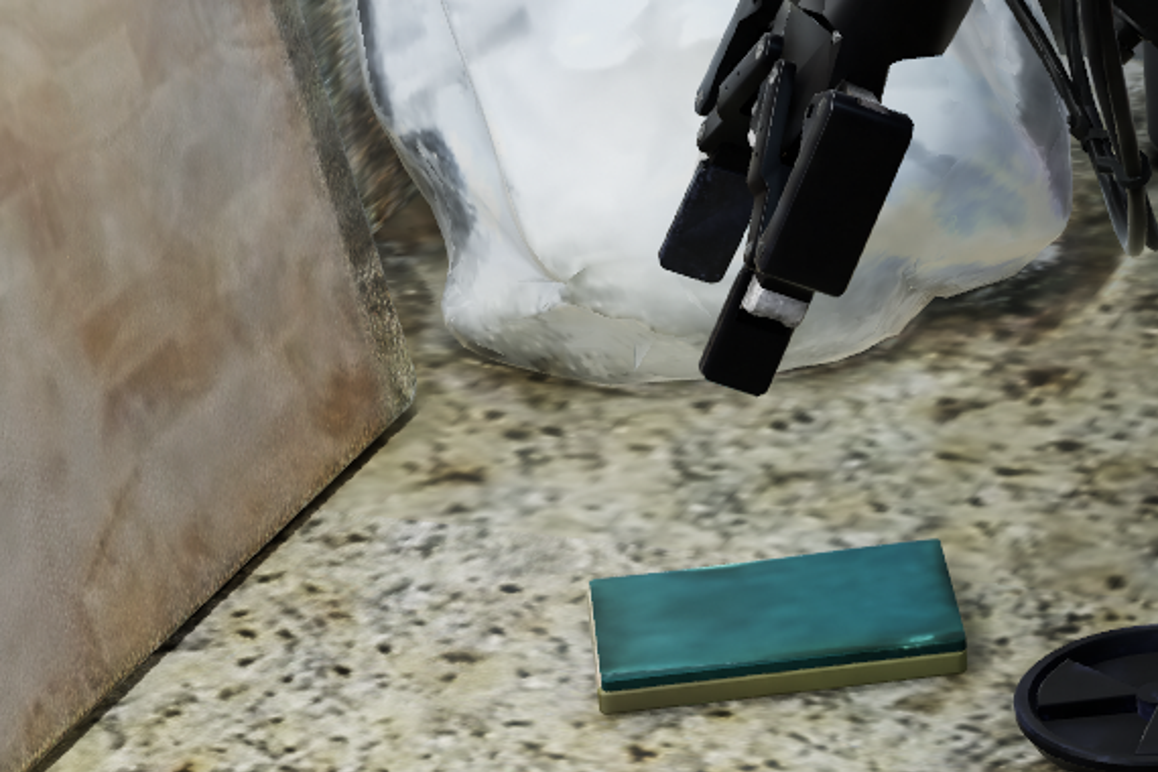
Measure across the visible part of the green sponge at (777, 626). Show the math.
Actual size ≈ 11.9 cm
Endpoints: (591, 648), (956, 605)
Size in pixels = √((956 − 591)² + (648 − 605)²) = 368 px
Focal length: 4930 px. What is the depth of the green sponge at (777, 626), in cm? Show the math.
Distance from the camera = focal length × actual size ÷ size in pixels = 4930 × 11.9 ÷ 368 = 159.4 cm
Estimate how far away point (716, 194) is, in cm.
158.7
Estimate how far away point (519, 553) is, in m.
1.685
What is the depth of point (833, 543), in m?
1.669
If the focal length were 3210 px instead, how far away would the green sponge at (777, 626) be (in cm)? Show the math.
Distance from the camera = focal length × actual size ÷ size in pixels = 3210 × 11.9 ÷ 368 = 103.8 cm
